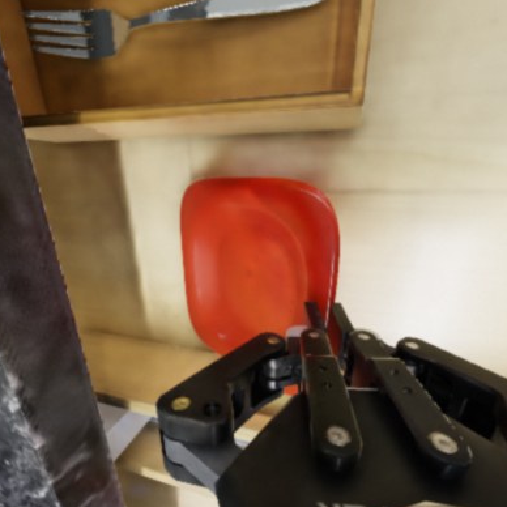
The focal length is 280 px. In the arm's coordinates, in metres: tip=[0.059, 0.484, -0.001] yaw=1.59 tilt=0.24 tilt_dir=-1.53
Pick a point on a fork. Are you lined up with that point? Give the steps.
Fork: at (110, 37)
Where the gripper would land: (327, 283)
Error right in the picture ~ -0.164 m
Error up in the picture ~ 0.166 m
Picture right, in the arm's axes = (cos(yaw), sin(yaw)) = (cos(1.59), sin(1.59)) = (-0.019, 1.000)
Picture up, in the arm's axes = (-sin(yaw), cos(yaw)) = (-1.000, -0.019)
Move = error right * picture right + error up * picture up = -0.164 * (-0.019, 1.000) + 0.166 * (-1.000, -0.019) = (-0.163, -0.167) m
Goal = tip + move = (0.059, 0.484) + (-0.163, -0.167) = (-0.104, 0.317) m
Distance to move = sqrt((-0.163)**2 + (-0.167)**2) = 0.233 m
Lined up (within 0.02 m)? 0.233 >= 0.02, so no
